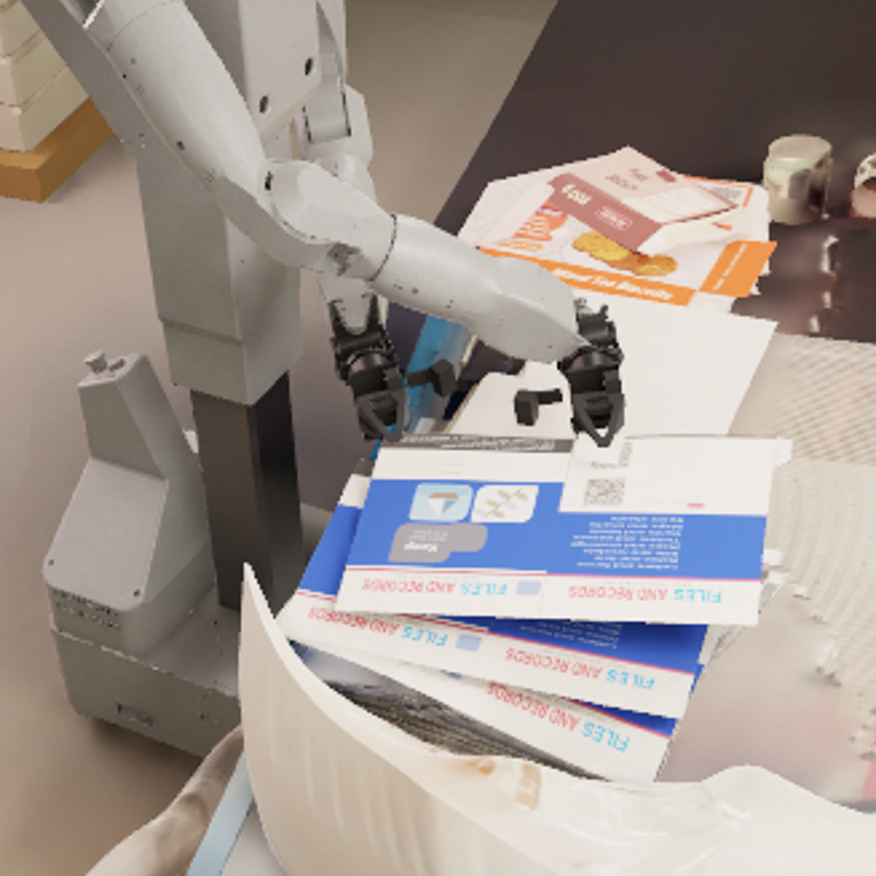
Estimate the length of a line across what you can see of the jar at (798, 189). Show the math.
True size ≈ 15.3 cm
Edges: (798, 137), (798, 224)
Apparent size = 224 − 137 = 87 px
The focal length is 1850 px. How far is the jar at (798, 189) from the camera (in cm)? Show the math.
Depth = focal length × true size ÷ apparent size = 1850 × 15.3 ÷ 87 = 325.3 cm
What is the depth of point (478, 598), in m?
2.178
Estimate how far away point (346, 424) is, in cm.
401.0
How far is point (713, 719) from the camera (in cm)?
221.6
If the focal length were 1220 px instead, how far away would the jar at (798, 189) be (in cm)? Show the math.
Depth = focal length × true size ÷ apparent size = 1220 × 15.3 ÷ 87 = 214.6 cm
